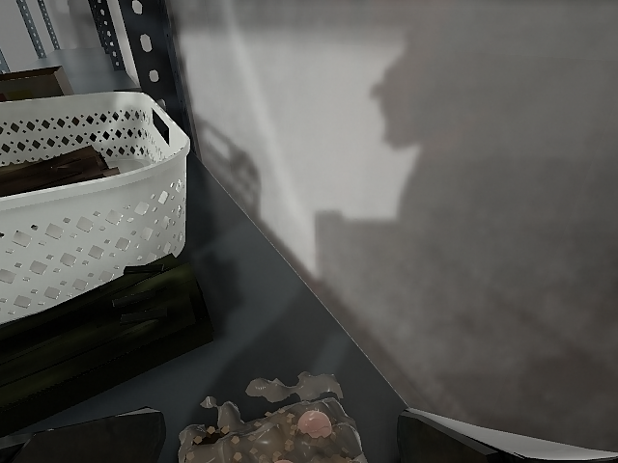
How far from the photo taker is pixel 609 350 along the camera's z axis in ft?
0.232

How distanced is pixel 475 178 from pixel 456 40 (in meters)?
0.033

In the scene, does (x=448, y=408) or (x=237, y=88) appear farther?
(x=237, y=88)

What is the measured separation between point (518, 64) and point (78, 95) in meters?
0.387

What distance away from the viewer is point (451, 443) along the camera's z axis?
6.6 centimetres

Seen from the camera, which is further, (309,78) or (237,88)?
(237,88)

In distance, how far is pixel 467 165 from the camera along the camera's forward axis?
8.9cm

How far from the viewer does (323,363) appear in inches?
5.63

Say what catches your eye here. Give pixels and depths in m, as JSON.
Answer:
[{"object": "white basket", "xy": [8, 285], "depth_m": 0.155}, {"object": "clear packet", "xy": [298, 436], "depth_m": 0.109}]

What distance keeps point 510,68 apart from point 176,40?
0.391 metres

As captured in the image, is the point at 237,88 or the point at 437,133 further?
the point at 237,88

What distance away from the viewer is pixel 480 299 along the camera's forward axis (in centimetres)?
9.7

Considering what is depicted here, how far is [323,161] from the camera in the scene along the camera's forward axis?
0.511 feet

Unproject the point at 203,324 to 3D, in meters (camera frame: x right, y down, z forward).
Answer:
(-0.047, 0.041, 0.156)

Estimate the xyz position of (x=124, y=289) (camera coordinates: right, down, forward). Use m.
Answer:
(-0.083, 0.026, 0.158)

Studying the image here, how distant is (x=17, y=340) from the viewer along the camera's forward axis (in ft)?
0.444

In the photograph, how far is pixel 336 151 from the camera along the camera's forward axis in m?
0.144

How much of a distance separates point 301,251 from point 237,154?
4.51 inches
